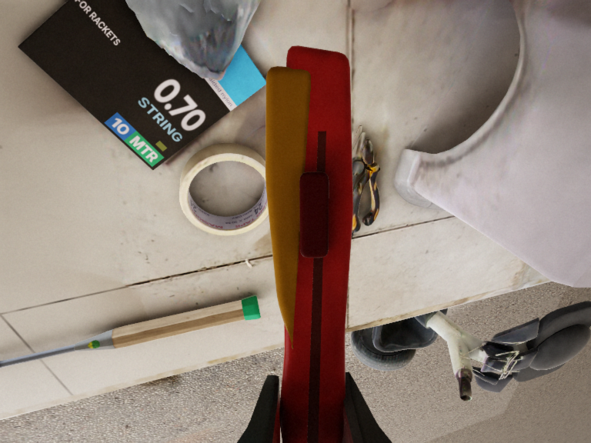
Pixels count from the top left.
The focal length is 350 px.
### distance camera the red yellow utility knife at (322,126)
105 mm

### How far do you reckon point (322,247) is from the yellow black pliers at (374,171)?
283 mm

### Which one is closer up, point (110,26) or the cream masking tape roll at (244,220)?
Point (110,26)

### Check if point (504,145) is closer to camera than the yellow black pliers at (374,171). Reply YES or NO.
YES

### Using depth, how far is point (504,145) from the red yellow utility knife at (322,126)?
236 mm

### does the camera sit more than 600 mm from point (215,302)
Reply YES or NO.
NO

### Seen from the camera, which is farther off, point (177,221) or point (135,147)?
Point (177,221)

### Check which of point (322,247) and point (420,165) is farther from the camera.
Point (420,165)

